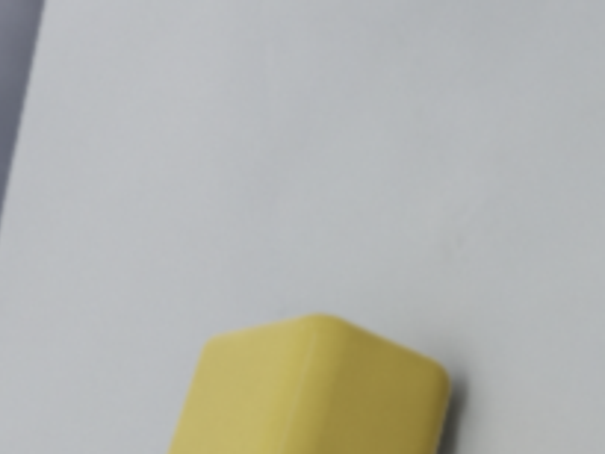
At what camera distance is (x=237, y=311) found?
27.7cm

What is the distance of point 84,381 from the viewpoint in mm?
350

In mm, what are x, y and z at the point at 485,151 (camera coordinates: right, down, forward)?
(30, -12, 213)

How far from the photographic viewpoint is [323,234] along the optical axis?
0.255m

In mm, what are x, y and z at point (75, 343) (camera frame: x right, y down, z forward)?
(-63, 32, 371)

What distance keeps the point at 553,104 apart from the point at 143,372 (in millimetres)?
146

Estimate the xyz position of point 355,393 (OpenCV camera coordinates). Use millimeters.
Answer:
(7, 23, 179)

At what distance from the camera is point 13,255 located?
1.603ft

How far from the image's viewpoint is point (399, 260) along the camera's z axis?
22.3 centimetres

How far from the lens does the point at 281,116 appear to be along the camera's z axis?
0.302 meters

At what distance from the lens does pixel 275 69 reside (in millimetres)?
320

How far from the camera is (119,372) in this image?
1.075 ft

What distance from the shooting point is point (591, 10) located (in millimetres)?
201
